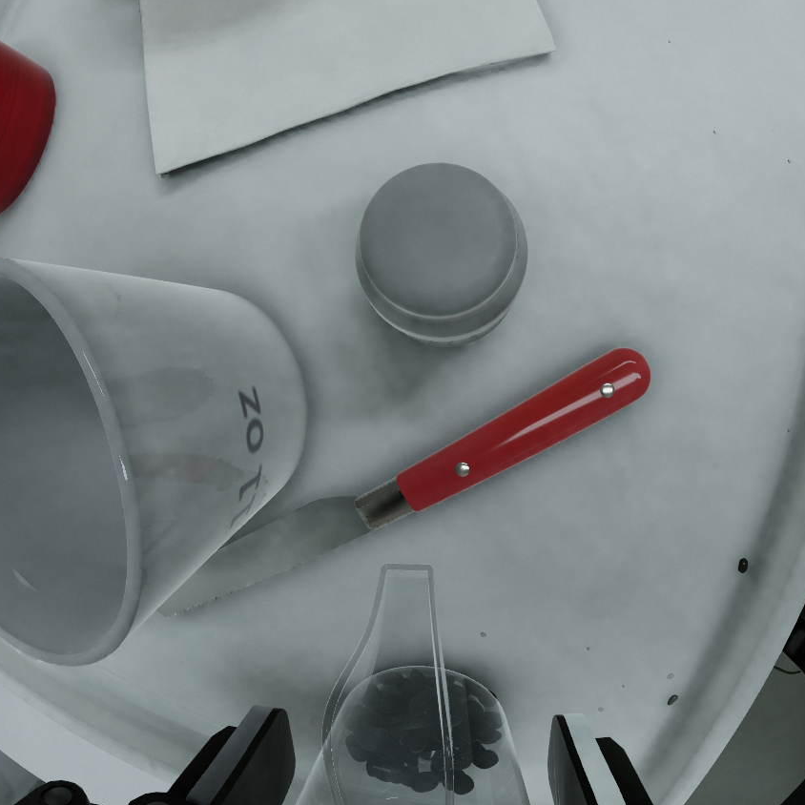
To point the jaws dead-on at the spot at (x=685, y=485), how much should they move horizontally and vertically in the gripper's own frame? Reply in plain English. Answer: In the gripper frame, pointing the fingers straight at the spot at (x=685, y=485) calls for a shift of 0.089 metres to the right and 0.046 metres up.
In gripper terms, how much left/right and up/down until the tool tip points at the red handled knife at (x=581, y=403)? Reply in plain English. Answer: Adjust 0.045 metres to the right and 0.075 metres up.
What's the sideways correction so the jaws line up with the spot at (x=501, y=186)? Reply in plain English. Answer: About 0.023 metres to the right, I think.
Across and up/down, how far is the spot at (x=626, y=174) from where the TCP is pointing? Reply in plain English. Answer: The move is 0.065 metres to the right and 0.151 metres up.
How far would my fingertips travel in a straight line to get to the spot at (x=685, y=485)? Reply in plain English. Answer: About 0.119 metres straight-line.
